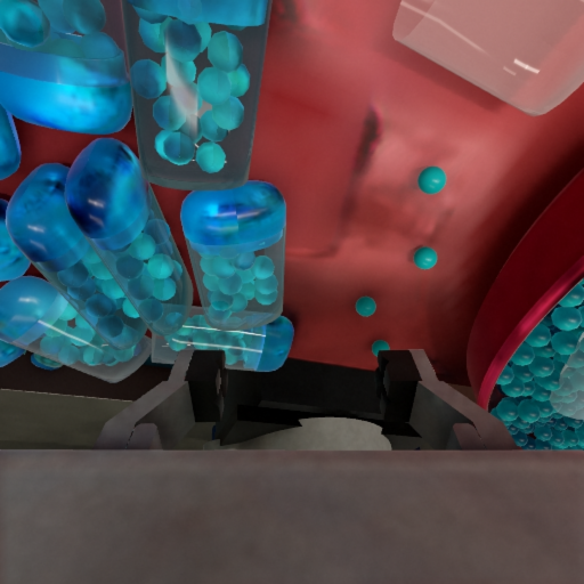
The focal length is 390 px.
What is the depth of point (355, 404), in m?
0.313
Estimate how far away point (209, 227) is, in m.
0.136
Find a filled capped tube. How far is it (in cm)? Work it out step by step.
Location: (232, 274)
Edge pixels: (197, 285), (283, 275)
Size in pixels = √((283 - 197)² + (285 - 275)²) = 87 px
Real size ≈ 3.6 cm
Distance from the camera = focal length × real size / size in pixels = 390 × 3.6 / 87 = 16.1 cm
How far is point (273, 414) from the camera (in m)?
0.290
